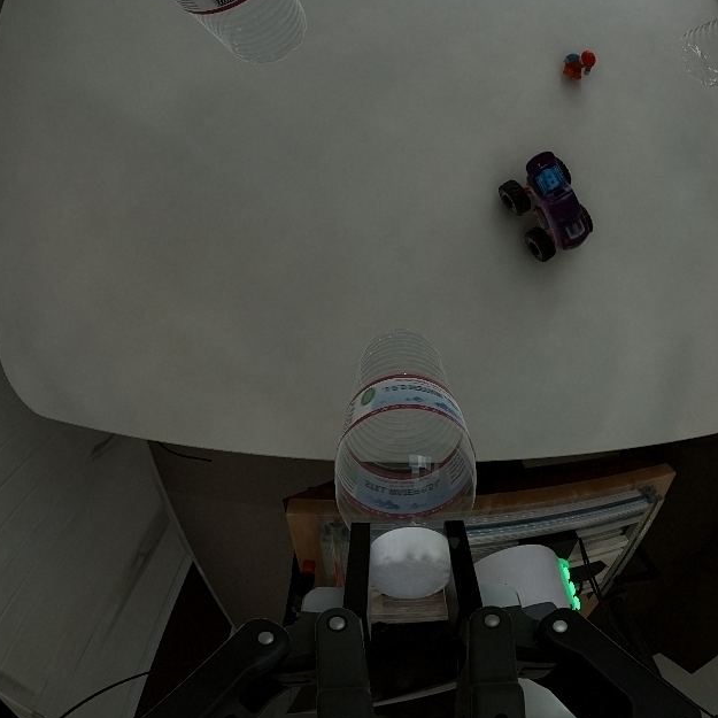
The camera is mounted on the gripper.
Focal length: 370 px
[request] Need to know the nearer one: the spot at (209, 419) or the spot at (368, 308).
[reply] The spot at (368, 308).
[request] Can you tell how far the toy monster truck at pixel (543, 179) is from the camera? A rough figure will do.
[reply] Roughly 20 centimetres.
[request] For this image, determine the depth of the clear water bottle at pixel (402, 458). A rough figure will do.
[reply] Roughly 12 centimetres.
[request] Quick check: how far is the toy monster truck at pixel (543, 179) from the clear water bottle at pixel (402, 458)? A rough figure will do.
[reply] Roughly 20 centimetres.
